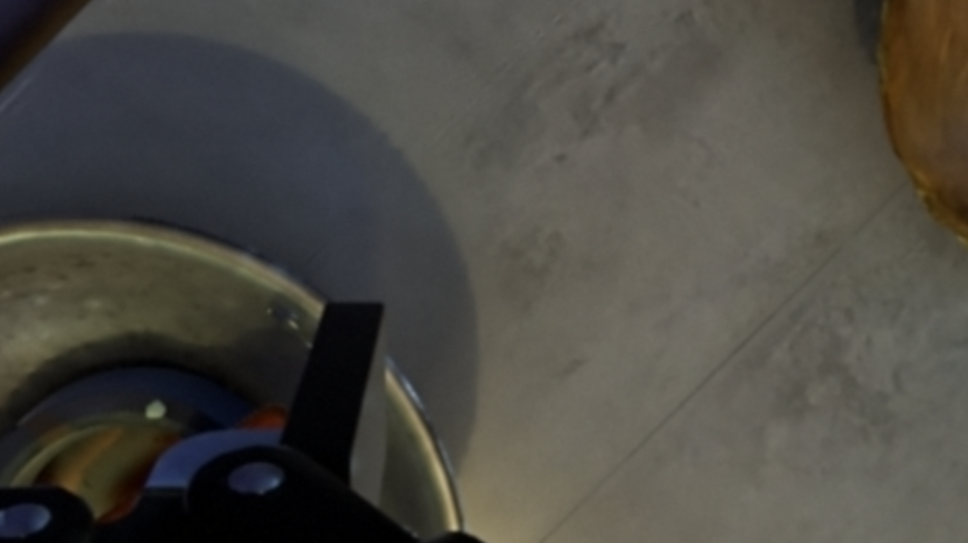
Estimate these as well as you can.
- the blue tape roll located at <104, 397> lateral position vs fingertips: left by 14.6 cm
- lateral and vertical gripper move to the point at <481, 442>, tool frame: left by 3.5 cm, down by 13.9 cm
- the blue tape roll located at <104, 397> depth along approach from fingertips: 18.5 cm
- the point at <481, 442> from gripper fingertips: 25.5 cm
